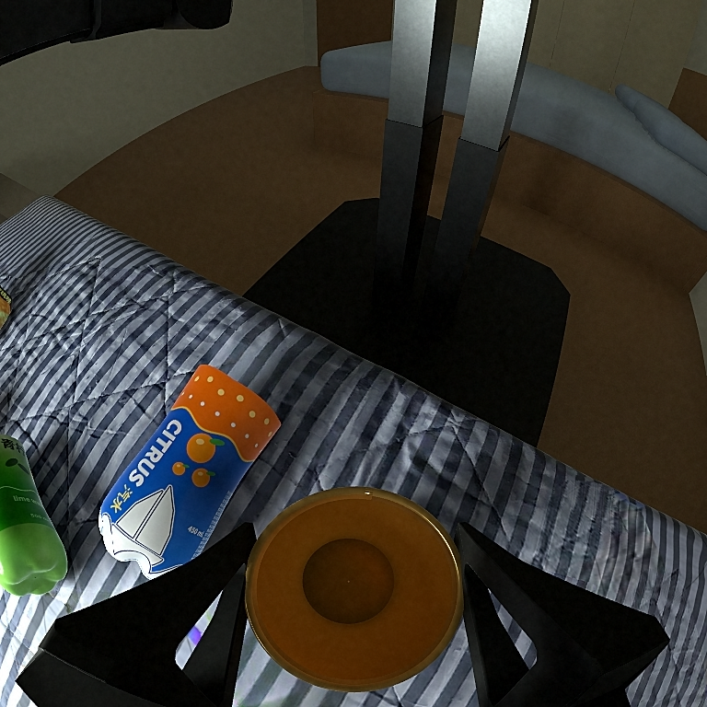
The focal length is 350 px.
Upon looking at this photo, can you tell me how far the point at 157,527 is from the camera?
0.142 meters

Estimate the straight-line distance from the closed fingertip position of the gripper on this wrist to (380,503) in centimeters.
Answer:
1.6

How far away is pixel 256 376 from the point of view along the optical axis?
262 mm

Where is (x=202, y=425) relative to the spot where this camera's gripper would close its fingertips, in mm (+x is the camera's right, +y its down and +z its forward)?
(-82, -24, 67)

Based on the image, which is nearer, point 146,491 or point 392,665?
point 392,665

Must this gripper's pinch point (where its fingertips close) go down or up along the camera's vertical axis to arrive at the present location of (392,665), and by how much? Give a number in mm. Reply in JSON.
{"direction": "down", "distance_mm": 40}

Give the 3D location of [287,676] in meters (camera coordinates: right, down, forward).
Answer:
(-0.040, 0.194, 0.144)

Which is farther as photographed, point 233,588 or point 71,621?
point 233,588

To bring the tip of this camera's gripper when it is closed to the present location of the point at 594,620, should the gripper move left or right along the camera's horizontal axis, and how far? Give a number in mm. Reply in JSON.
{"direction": "right", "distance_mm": 44}

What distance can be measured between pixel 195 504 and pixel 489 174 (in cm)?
42.2

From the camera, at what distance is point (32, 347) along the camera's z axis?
27.2 centimetres

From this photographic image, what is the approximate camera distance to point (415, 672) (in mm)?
75

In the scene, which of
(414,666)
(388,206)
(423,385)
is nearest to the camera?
(414,666)

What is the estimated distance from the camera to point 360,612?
14.4 centimetres

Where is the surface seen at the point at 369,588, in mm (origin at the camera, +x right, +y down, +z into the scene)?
(8, 121, 152)

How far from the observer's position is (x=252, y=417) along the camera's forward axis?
0.187 m

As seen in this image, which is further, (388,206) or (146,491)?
(388,206)

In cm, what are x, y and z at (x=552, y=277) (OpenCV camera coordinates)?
(46.7, -17.8, 71.5)

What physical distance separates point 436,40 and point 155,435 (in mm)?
446

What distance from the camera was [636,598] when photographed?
156mm

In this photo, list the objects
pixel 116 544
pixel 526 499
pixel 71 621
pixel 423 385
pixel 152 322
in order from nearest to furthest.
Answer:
pixel 71 621
pixel 116 544
pixel 526 499
pixel 152 322
pixel 423 385

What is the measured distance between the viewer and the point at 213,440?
0.173 m

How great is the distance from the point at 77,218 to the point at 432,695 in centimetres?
71.0

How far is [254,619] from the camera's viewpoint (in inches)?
3.28

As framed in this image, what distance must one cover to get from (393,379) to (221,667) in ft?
0.737

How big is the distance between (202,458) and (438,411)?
16.9cm

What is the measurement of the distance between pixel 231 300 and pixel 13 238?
20.70 inches
